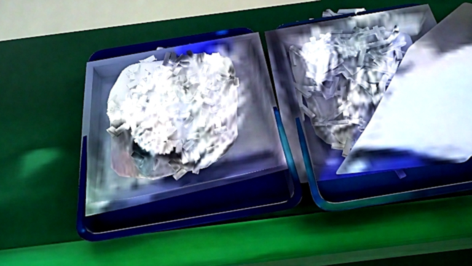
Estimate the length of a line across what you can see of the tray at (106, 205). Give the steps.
Real size ≈ 25.8 cm
Edge pixels: (81, 148), (280, 115)
Size in pixels = √((280 − 81)² + (148 − 115)²) = 202 px
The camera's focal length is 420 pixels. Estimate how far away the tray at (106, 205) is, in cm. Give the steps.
Depth = focal length × real size ÷ size in pixels = 420 × 25.8 ÷ 202 = 53.6 cm
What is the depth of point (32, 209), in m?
0.526
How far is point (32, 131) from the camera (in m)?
0.595
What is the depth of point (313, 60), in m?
0.597
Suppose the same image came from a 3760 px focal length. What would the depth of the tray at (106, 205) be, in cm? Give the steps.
Depth = focal length × real size ÷ size in pixels = 3760 × 25.8 ÷ 202 = 480.2 cm
